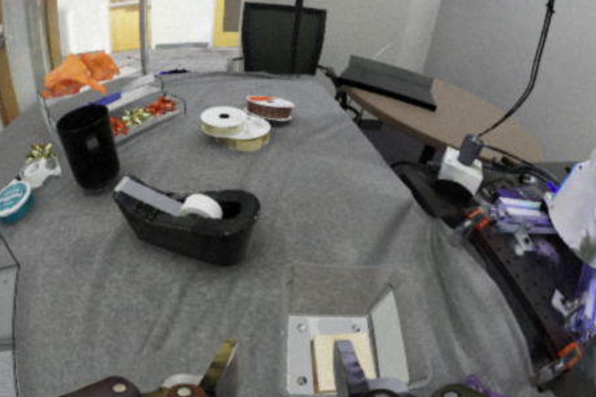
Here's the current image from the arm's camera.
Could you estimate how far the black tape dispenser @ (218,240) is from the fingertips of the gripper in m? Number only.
0.155

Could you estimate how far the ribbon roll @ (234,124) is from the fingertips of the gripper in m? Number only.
0.389

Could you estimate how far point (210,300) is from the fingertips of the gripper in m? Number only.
0.164

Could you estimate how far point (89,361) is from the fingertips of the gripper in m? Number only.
0.211

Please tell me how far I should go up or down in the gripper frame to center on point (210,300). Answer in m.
0.028 down

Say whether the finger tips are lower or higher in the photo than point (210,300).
lower

